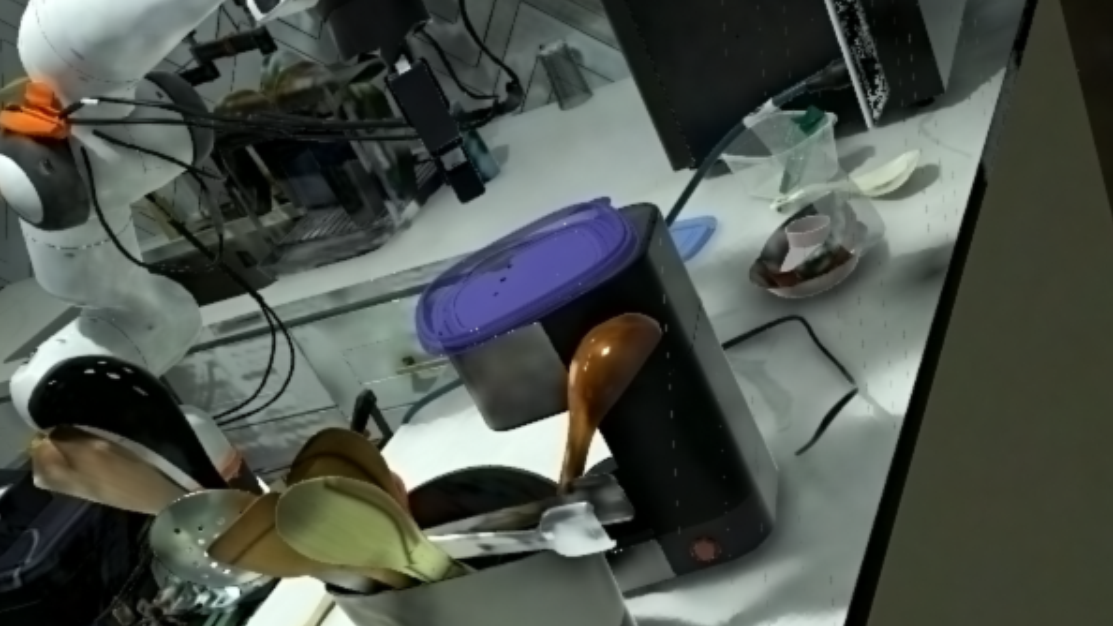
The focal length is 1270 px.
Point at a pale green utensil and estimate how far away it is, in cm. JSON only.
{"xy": [358, 516], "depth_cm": 74.9}
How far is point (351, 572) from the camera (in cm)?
84.7
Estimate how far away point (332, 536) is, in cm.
74.6
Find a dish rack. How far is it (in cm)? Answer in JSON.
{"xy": [368, 203], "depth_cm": 211.8}
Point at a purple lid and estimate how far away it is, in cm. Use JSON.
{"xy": [531, 289], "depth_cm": 89.0}
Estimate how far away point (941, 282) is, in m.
1.209
